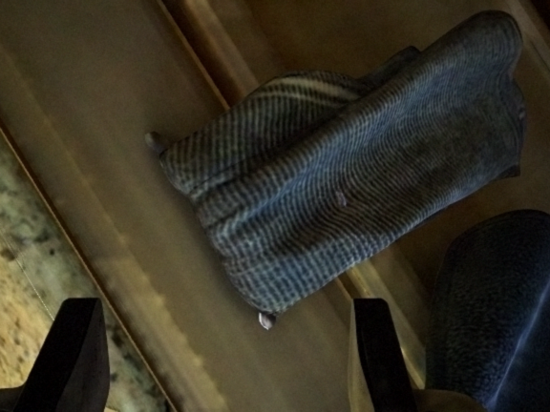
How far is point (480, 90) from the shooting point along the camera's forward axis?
569mm

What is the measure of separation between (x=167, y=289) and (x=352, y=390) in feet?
0.809

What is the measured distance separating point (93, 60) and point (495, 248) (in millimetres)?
295

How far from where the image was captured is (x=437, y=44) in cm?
51.9

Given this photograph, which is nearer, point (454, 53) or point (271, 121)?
point (271, 121)

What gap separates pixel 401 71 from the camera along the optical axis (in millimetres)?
486

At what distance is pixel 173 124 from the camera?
433 mm

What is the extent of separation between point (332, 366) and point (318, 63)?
0.248 meters

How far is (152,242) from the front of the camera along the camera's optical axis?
38.5 cm

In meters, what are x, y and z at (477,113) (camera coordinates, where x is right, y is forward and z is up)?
(0.151, 0.558, 0.068)

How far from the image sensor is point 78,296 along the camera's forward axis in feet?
1.072

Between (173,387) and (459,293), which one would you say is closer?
(173,387)

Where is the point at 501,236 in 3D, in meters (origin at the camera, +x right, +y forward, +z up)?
(0.160, 0.530, -0.021)

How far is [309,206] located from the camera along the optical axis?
0.417 meters

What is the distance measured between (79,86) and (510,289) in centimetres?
29.6

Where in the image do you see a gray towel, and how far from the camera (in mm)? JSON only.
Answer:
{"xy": [293, 230], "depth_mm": 405}

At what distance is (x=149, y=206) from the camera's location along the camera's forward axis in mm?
395

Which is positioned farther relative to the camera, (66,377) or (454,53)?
(454,53)
